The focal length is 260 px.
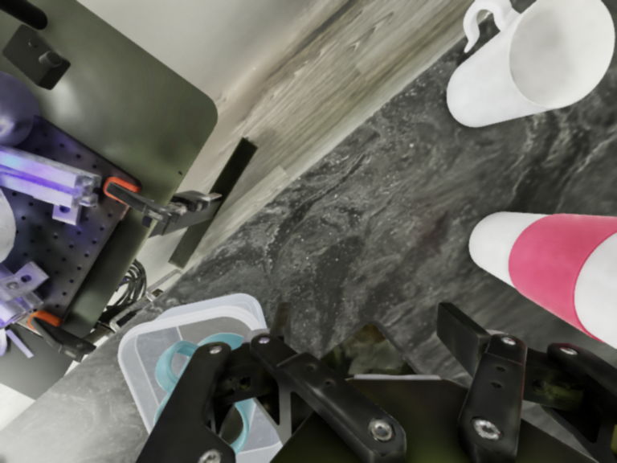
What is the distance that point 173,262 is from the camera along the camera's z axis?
1.087 m

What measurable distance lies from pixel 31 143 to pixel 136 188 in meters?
0.157

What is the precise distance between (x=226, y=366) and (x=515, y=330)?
354 mm

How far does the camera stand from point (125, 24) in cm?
98.7

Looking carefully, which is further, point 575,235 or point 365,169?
point 365,169

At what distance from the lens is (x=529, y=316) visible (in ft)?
0.992

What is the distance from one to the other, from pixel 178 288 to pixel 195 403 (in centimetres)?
24.2

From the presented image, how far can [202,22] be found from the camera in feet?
3.247

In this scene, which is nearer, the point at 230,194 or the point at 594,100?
the point at 594,100

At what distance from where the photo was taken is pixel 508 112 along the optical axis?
0.201 metres

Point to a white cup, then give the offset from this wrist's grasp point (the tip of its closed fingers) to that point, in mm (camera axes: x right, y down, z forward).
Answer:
[535,62], offset (163, -195, 57)

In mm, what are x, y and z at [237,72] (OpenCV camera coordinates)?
(-285, -635, 1025)

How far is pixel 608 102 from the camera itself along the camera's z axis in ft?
0.845

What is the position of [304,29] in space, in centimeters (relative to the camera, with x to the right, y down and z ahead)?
(-1.4, -78.9, 99.9)

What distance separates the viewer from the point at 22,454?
0.329 metres

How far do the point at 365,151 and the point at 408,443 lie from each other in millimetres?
243

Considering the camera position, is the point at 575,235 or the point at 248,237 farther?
the point at 248,237

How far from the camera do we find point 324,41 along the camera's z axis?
1.009 meters
